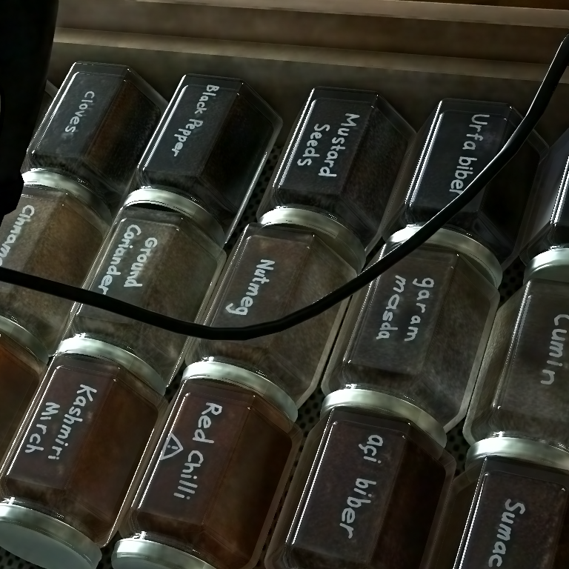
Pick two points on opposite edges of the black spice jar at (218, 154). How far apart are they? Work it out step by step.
True span ≈ 6.8 cm
Edge pixels: (157, 124), (259, 174)
Apparent span = √((259 − 157)² + (174 − 124)²) = 114 px
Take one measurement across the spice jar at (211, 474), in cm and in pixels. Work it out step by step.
True span ≈ 8.7 cm
Edge pixels: (184, 551), (243, 389)
Apparent span = √((243 − 184)² + (551 − 389)²) = 172 px
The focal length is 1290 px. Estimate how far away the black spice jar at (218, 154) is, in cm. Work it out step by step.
Distance = focal length × true span ÷ apparent span = 1290 × 6.8 ÷ 114 = 76.9 cm
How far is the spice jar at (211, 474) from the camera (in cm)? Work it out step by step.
Distance = focal length × true span ÷ apparent span = 1290 × 8.7 ÷ 172 = 65.2 cm
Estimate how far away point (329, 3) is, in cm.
73.1
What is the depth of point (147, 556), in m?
0.612
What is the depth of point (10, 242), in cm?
74.8
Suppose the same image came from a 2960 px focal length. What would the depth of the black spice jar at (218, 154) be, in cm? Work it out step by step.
Distance = focal length × true span ÷ apparent span = 2960 × 6.8 ÷ 114 = 176.6 cm
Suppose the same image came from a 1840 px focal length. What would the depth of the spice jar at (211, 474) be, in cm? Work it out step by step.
Distance = focal length × true span ÷ apparent span = 1840 × 8.7 ÷ 172 = 93.1 cm
